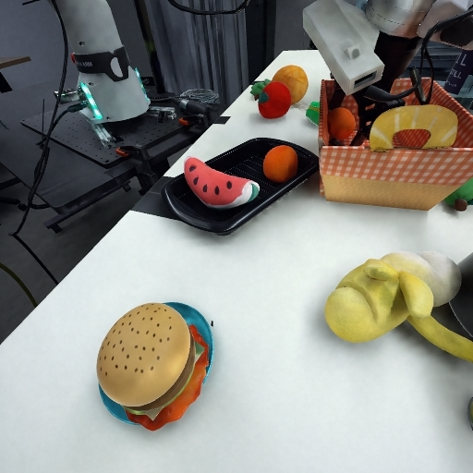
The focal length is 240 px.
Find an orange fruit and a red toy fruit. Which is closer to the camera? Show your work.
Orange fruit: at (344, 119), depth: about 41.7 cm
Red toy fruit: at (275, 94), depth: about 53.6 cm
Comparison: 41.7 < 53.6
Answer: orange fruit
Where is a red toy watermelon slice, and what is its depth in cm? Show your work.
Location: (228, 188)
Edge pixels: (208, 207), (223, 172)
Size in the image = sqrt((223 - 208)^2 + (207 - 172)^2) = 38 px
Real size: about 5.1 cm
Depth = focal length * real size / size in the image = 240 * 5.1 / 38 = 32.2 cm
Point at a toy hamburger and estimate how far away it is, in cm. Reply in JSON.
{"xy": [149, 349], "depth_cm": 15.4}
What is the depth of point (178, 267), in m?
0.287
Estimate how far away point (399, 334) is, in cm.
21.6
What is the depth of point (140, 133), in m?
0.652
